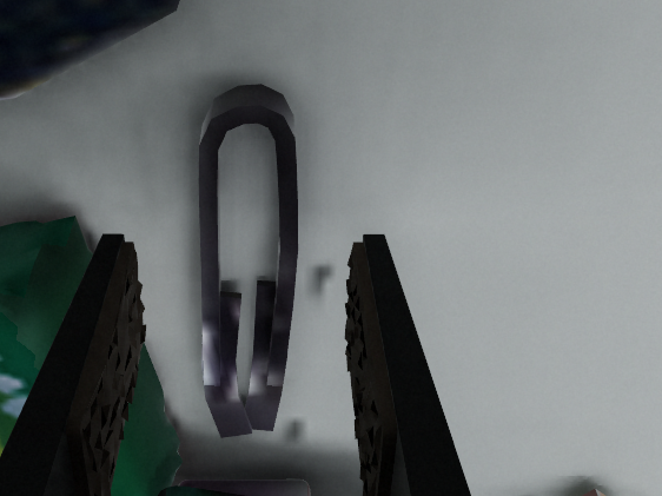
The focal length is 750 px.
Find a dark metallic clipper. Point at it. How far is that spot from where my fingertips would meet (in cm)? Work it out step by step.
Where the fingertips would meet: at (244, 291), depth ~ 14.8 cm
Dark metallic clipper: at (226, 392), depth ~ 20.0 cm
Ahead = object depth - fingertip depth = 20.0 - 14.8 = 5.2 cm
Right of the fingertips ~ -0.7 cm
Down from the fingertips ~ 3.7 cm
Distance = sqrt(ahead**2 + right**2 + down**2) = sqrt(5.2**2 + (-0.7)**2 + 3.7**2) = 6.4 cm
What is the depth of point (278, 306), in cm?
17.7
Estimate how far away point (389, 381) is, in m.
0.11
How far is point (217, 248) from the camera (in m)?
0.17
